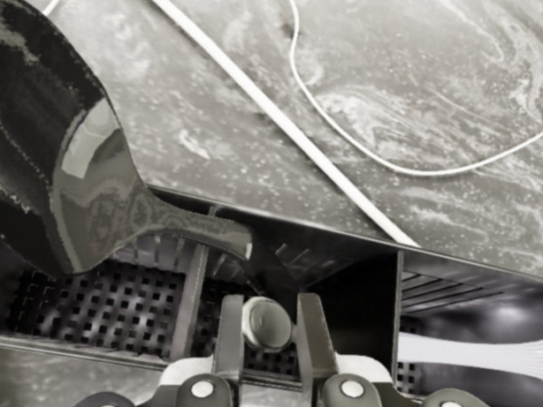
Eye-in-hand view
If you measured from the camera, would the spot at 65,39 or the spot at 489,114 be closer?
The spot at 65,39 sits closer.
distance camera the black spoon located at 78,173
I'd say 122 mm.
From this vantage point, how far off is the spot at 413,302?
Its depth is about 238 mm.
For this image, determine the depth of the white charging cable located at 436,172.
That's 320 mm.
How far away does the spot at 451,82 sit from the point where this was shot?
The spot at 451,82 sits about 360 mm away.
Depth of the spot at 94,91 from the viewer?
I'd say 122 mm.
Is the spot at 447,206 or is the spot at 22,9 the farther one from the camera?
Probably the spot at 447,206.
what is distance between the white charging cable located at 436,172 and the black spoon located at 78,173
approx 267 mm
